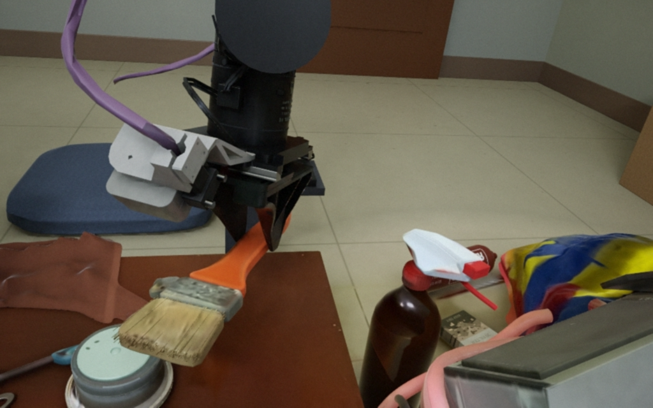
**please estimate depth for point 486,381
Give it in mm. Just the number.**
278

**please estimate depth for the reddish-brown cloth at 74,282
Give it in mm. Just the number.**
468

**please estimate depth for the orange paint brush at 221,287
Give it in mm. Just the number.**
349

**please estimate depth for point 100,153
Give it in mm. Just the number.**
1074

**please estimate depth for point 534,262
Give it in mm. Just the number.**
717

**please estimate depth for point 478,250
Give it in mm. Just the number.**
862

